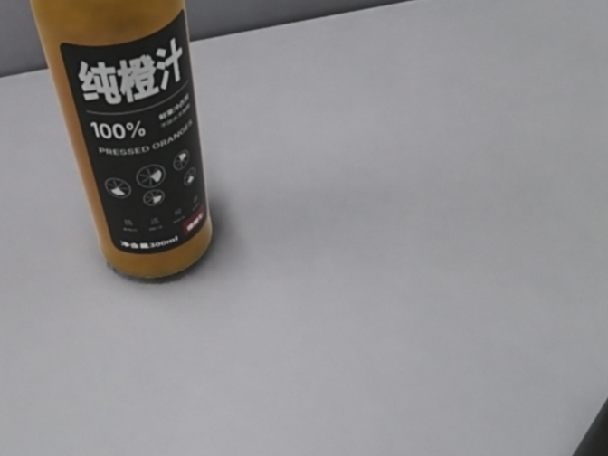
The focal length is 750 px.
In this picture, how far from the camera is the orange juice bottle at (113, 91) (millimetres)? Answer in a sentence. The orange juice bottle at (113, 91) sits 261 millimetres from the camera.
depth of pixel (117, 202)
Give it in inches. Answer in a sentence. The estimated depth of pixel (117, 202) from the camera is 11.9 inches.
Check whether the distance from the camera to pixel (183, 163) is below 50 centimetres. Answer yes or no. Yes.
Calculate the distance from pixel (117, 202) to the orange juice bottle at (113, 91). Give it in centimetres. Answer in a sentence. The orange juice bottle at (113, 91) lies at a distance from pixel (117, 202) of about 5.5 centimetres.
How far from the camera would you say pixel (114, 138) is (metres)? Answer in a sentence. From where the picture was taken, pixel (114, 138) is about 0.277 metres away.
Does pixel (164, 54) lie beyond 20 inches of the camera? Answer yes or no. No.
